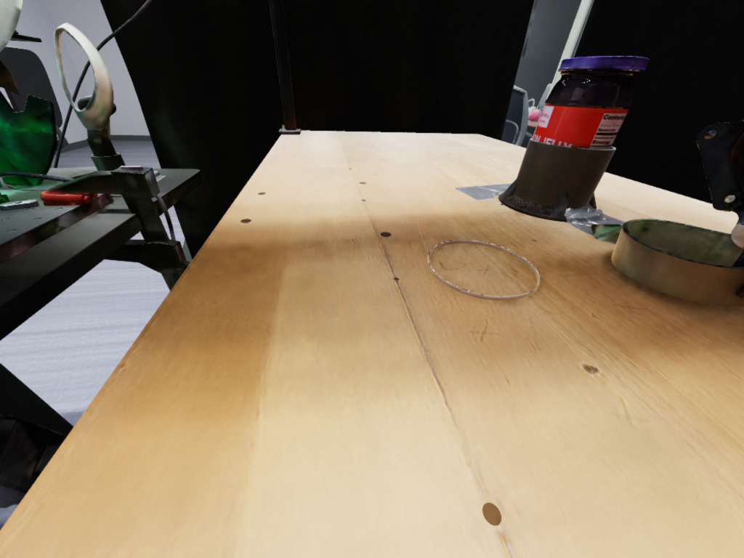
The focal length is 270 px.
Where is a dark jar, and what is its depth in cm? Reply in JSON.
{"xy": [598, 100], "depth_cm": 24.0}
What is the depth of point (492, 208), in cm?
31.1
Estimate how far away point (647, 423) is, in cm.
11.1
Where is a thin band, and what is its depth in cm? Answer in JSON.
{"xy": [468, 241], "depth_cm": 23.5}
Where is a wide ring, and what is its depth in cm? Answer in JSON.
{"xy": [712, 256], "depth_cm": 21.0}
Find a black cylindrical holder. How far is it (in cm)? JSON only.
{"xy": [572, 189], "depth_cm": 27.9}
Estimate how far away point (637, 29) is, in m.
0.63
